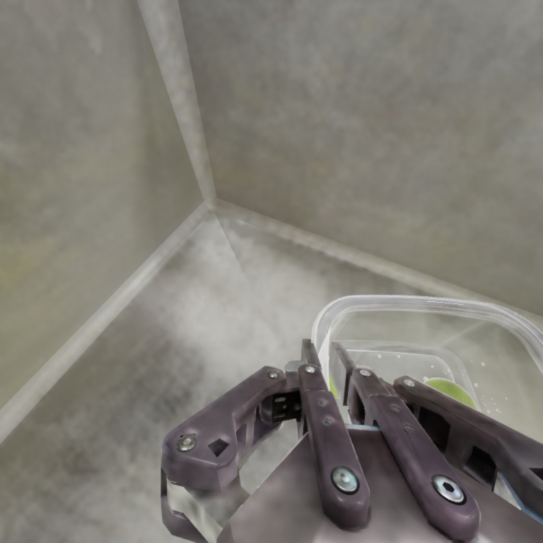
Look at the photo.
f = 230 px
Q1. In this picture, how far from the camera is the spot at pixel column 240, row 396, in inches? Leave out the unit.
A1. 3.6

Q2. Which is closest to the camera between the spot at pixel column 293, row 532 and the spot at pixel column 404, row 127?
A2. spot at pixel column 293, row 532

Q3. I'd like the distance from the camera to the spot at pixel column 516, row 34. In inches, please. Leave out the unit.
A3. 4.6

